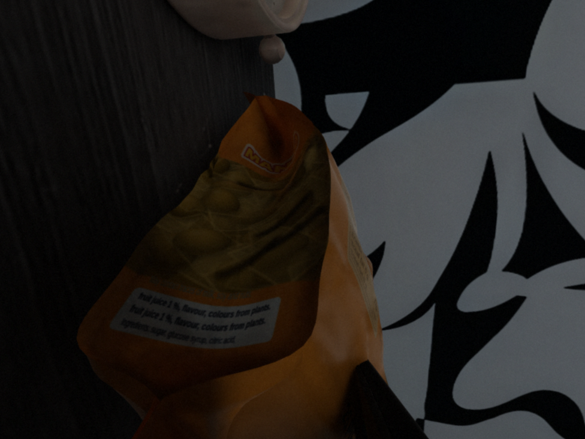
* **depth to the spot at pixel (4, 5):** 0.083m
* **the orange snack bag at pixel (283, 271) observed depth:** 0.081m
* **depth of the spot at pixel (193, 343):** 0.074m
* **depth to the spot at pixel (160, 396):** 0.070m
